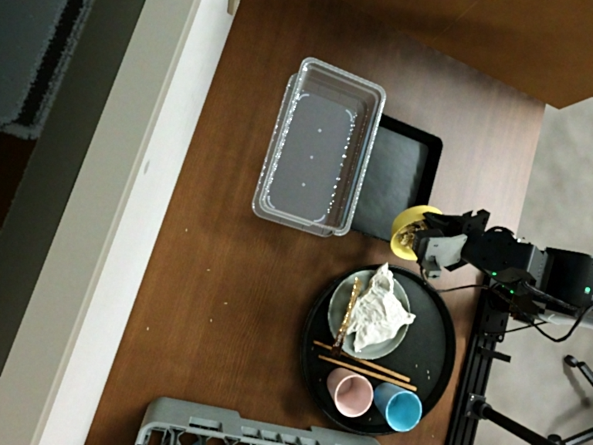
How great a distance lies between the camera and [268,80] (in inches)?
32.68

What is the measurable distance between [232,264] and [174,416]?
0.945ft

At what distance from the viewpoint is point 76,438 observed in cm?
60.5

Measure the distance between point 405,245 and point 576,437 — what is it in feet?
5.518

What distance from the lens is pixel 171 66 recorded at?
1.328 ft

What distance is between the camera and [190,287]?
2.521 feet

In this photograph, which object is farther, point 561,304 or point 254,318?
point 254,318

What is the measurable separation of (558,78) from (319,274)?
710 millimetres

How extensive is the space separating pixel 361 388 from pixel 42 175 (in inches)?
27.22

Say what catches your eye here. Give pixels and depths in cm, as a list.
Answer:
- grey dishwasher rack [164,407]: 70.4 cm
- wooden chopstick [321,357]: 81.1 cm
- yellow bowl [397,248]: 77.6 cm
- white crumpled tissue [368,311]: 82.0 cm
- pink cup [346,394]: 81.3 cm
- clear plastic bin [333,168]: 84.4 cm

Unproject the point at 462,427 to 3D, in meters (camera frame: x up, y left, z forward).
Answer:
(-0.460, -0.374, 0.876)

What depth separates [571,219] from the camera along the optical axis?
191.2cm

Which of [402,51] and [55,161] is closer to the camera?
[55,161]

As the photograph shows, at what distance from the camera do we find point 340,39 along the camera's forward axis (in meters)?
0.875

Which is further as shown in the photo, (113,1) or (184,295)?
(184,295)

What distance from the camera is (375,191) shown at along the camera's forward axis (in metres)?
0.870

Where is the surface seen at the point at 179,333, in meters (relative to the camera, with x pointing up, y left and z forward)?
(-0.216, 0.228, 0.759)

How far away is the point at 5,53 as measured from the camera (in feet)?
0.699
